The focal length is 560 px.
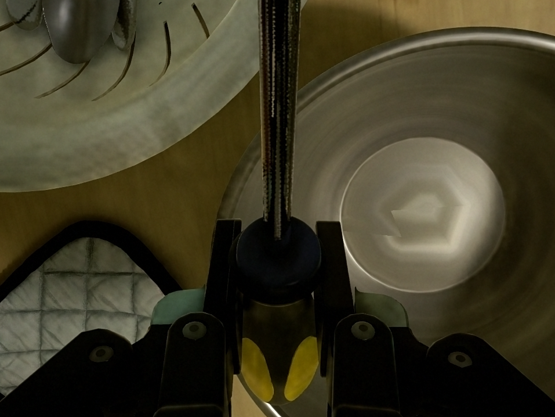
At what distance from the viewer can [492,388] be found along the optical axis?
101 millimetres

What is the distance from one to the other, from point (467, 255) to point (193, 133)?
19.0 centimetres

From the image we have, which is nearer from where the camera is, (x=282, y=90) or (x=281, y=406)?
(x=282, y=90)

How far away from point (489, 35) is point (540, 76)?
0.199ft

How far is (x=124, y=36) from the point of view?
1.002ft

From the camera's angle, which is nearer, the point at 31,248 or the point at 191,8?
the point at 191,8

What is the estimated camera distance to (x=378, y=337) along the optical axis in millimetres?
112

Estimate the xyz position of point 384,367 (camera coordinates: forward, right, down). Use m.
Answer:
(0.105, 0.020, 0.030)

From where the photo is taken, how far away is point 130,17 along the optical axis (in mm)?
297

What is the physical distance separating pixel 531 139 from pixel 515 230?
2.39 inches

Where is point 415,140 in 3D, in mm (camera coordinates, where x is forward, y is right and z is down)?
(336, 83, -41)

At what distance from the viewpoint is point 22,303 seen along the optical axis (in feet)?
1.257

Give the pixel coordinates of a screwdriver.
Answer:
(286, 359)

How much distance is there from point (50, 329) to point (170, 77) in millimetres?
260

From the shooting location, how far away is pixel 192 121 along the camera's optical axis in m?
0.190

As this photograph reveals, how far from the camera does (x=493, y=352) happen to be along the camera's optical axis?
0.108 metres

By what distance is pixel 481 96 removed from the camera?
11.80 inches

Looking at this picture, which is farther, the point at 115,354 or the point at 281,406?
the point at 281,406
